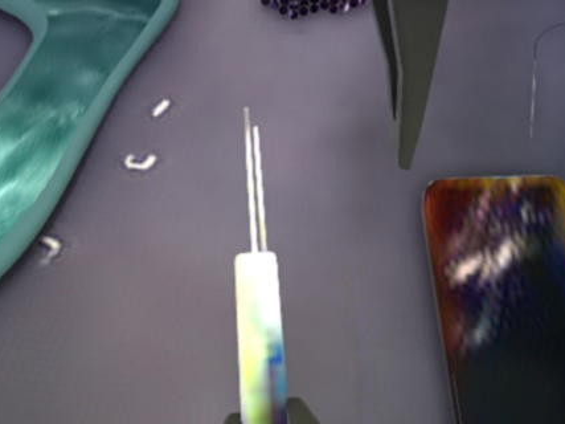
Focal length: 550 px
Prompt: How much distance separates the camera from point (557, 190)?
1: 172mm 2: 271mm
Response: 2

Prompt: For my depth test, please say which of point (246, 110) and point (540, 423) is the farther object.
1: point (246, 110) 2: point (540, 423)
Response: 2

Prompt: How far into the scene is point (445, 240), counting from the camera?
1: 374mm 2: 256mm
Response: 2

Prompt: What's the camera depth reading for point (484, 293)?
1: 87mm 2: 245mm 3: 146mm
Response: 2

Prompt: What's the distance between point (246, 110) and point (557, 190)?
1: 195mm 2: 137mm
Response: 1

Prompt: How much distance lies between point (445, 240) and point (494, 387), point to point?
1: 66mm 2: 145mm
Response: 1

